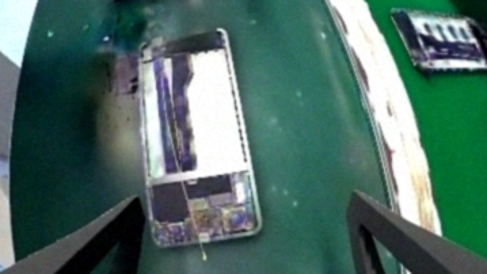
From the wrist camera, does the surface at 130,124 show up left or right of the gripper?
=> left
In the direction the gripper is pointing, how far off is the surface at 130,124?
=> 10.0 centimeters
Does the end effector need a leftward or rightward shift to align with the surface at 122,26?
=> left
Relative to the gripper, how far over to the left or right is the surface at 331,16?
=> right 8.1 centimeters
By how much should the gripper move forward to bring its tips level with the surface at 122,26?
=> 17.1 centimeters
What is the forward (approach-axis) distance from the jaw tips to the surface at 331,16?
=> 17.5 centimeters
